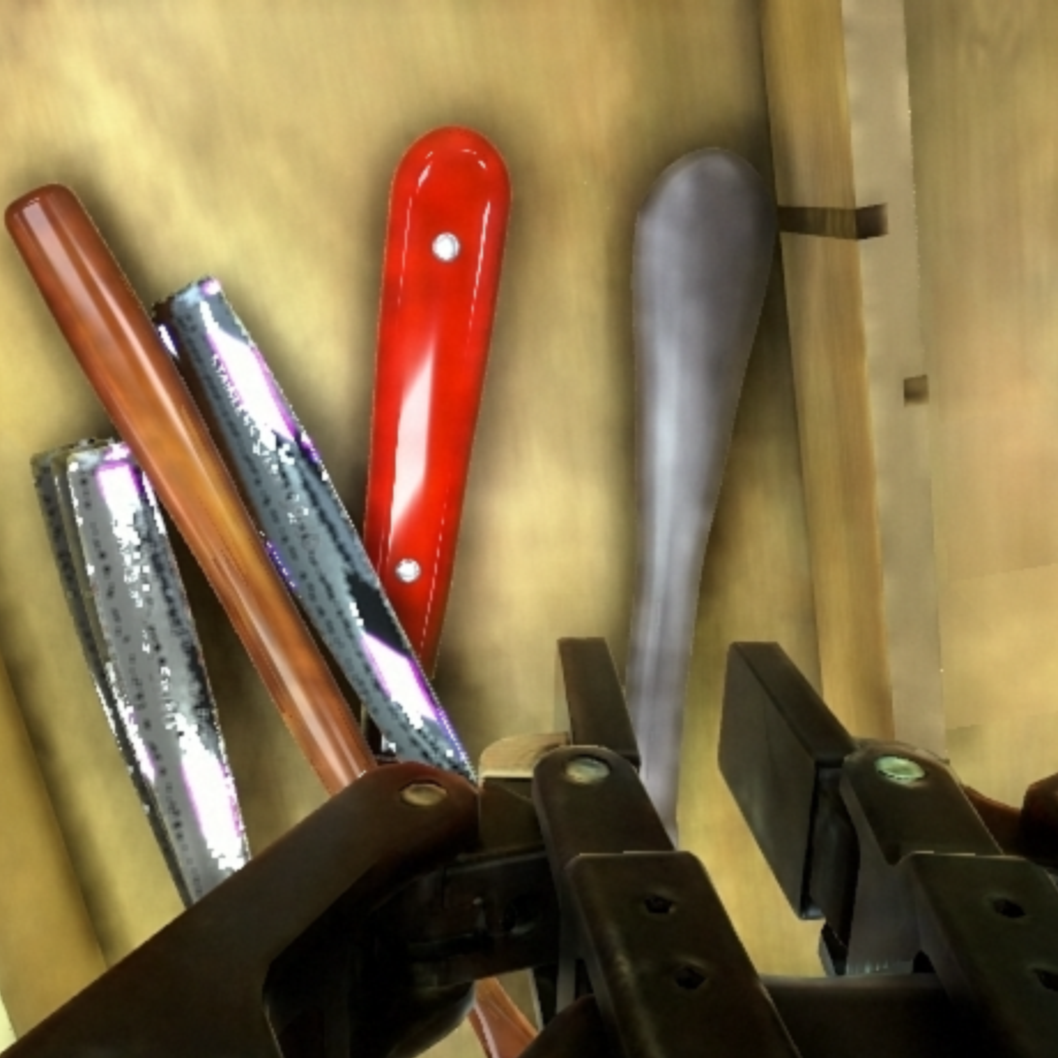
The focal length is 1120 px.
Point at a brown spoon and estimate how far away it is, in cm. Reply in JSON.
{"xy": [100, 327], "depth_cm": 16.4}
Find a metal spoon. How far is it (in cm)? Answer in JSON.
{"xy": [136, 539], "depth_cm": 17.2}
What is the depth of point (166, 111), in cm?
16.6
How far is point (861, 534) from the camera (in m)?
0.16
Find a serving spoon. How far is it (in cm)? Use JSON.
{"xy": [341, 612], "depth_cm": 17.6}
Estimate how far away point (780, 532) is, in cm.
18.5
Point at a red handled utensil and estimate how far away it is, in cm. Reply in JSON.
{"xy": [435, 403], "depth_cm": 16.9}
